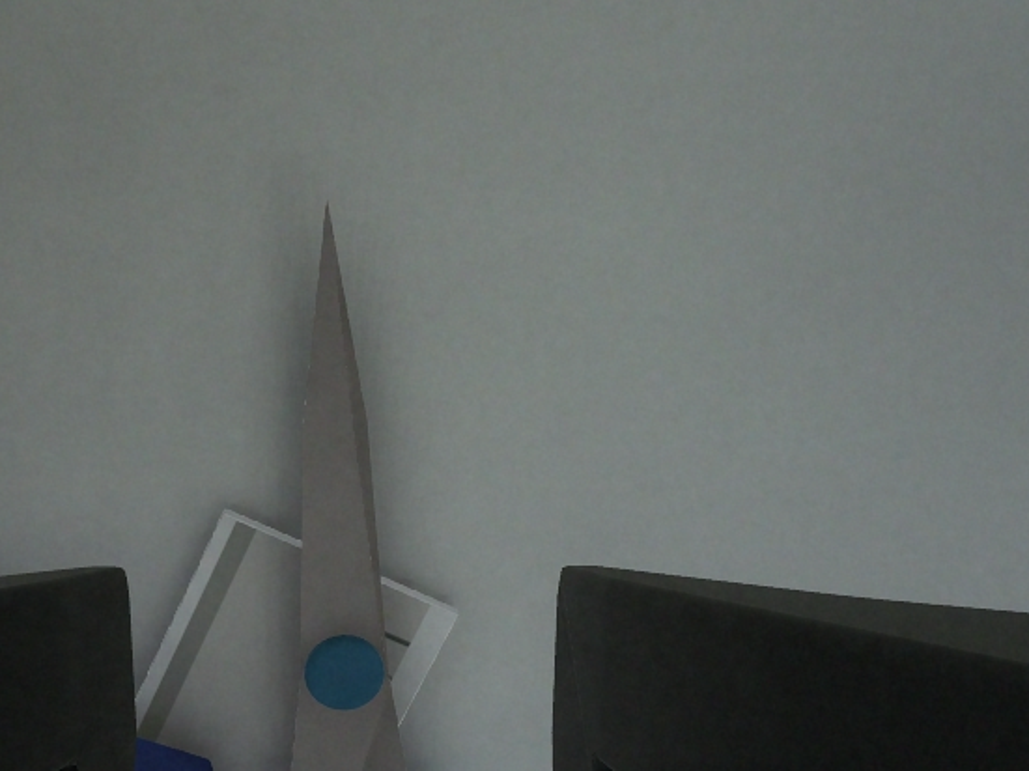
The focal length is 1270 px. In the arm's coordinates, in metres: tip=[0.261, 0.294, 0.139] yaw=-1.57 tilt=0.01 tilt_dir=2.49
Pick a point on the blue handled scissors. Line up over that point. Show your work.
Blue handled scissors: pixel (337, 695)
Going straight down, the gripper lands at: (363, 366)
Gap right in the image ≈ -0.003 m
Gap up in the image ≈ -0.039 m
Image right, in the arm's axes = (cos(yaw), sin(yaw)) = (cos(-1.57), sin(-1.57)) = (0.001, -1.000)
Image up, in the arm's axes = (-sin(yaw), cos(yaw)) = (1.000, 0.001)
Move = gap right × image right + gap up × image up = -0.003 × (0.001, -1.000) + (-0.039) × (1.000, 0.001) = (-0.039, 0.003) m
Goal = tip + move = (0.261, 0.294) + (-0.039, 0.003) = (0.222, 0.297) m
Length of the move = √((-0.039)² + 0.003²) = 0.039 m
Lined up already (within 0.02 m)? 0.039 ≥ 0.02, so no
